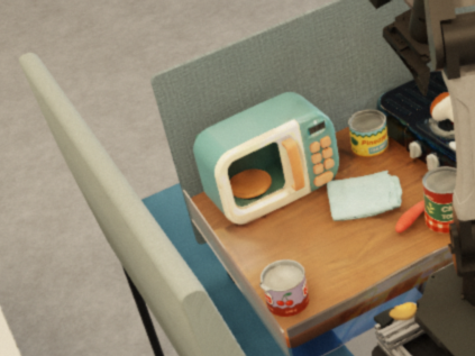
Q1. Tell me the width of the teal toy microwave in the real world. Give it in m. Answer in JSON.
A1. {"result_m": 0.24}

